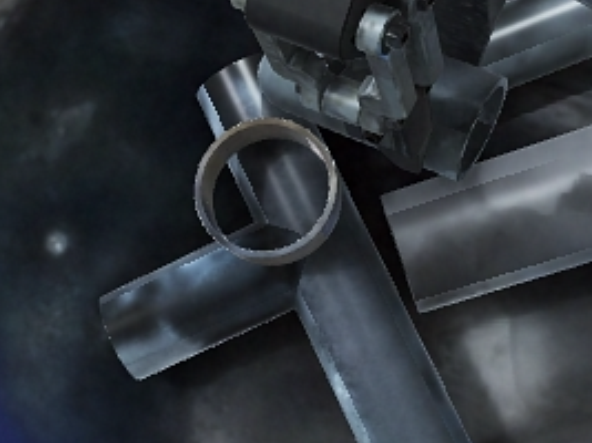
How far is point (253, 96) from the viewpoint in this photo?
0.38 metres

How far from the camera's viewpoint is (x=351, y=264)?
36.4 cm

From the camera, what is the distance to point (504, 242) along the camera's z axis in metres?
0.35

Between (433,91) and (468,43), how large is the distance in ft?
0.06

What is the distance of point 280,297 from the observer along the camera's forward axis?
1.212 ft

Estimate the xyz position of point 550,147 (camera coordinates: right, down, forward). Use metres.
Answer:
(0.075, -0.022, 0.361)

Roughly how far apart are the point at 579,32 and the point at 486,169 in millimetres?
53

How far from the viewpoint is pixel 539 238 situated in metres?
0.35

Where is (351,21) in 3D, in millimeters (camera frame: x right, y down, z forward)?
(11, -41, 239)

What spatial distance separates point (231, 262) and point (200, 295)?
0.01m

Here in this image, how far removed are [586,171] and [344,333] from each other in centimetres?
8.5

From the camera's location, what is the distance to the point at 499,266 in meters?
0.36

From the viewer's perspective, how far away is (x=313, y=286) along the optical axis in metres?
0.36

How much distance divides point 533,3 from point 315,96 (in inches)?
4.66

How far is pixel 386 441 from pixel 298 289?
0.06 meters

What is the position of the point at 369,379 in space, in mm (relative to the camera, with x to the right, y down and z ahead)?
(22, 50, 357)

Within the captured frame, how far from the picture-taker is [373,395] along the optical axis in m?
0.36

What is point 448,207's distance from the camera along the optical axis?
356 mm
